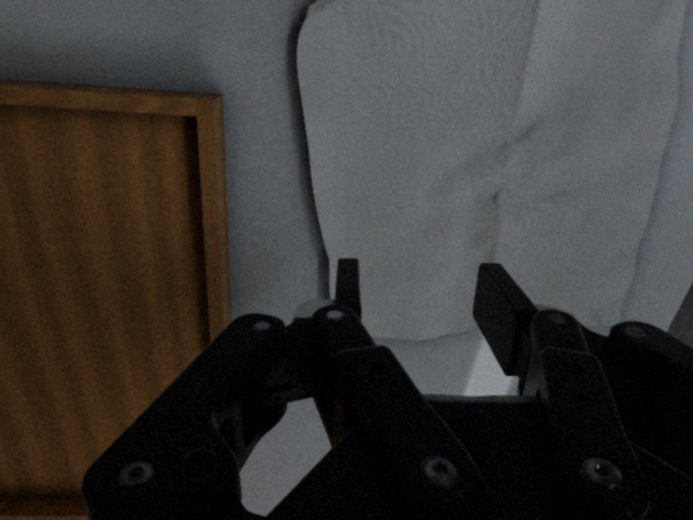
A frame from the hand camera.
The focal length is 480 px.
The spot at pixel (24, 163) closer than the spot at pixel (666, 243)?
=> Yes
Of the spot at pixel (179, 343) and the wooden tray near (210, 203), which one is farther from the camera?
=> spot at pixel (179, 343)
what depth is the spot at pixel (145, 217) at
Answer in centimetres. A rough figure will do. Number only.
=> 27
Tell me how far into the scene the spot at pixel (216, 313) sits, measured from the camera. Answer in centimetres. A rough figure will do. Number only.
=> 27
How much depth separates the spot at pixel (337, 406) from the spot at pixel (450, 184), in centimetres? A rough figure will do. Number only.
=> 16
What's the spatial distance between the spot at pixel (216, 313) and the wooden tray near (210, 203), in centimetres? A rough figure will do. Number only.
=> 7
If you measured straight from the spot at pixel (145, 217) to the spot at pixel (666, 243) with a ruler, what would you get, in centimetres? A rough figure will do. Number only.
=> 31
